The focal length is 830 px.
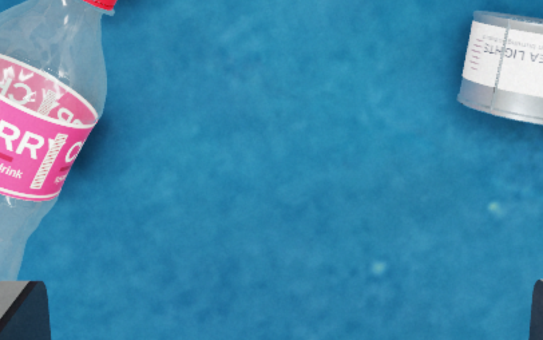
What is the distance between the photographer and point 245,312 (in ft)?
1.29

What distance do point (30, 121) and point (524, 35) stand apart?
0.19m

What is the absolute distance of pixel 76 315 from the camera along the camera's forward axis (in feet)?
1.30

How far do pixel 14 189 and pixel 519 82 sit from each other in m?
0.20

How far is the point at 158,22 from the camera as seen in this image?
14.24 inches

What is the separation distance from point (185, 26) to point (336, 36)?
0.217 ft

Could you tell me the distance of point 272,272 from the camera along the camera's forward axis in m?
0.39

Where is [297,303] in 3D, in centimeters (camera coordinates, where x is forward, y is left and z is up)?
(39.3, -1.2, -6.3)

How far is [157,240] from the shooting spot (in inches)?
15.22

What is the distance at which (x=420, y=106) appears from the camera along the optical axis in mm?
368

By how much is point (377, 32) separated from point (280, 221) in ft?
0.32

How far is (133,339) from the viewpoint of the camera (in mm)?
399

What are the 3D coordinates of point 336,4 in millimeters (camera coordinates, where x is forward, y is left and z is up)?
(358, -28, 72)

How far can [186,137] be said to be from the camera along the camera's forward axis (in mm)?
374

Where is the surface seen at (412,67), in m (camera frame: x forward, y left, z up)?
(0.364, -0.062, 0.045)

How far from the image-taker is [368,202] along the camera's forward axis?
380mm

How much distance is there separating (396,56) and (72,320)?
196 millimetres
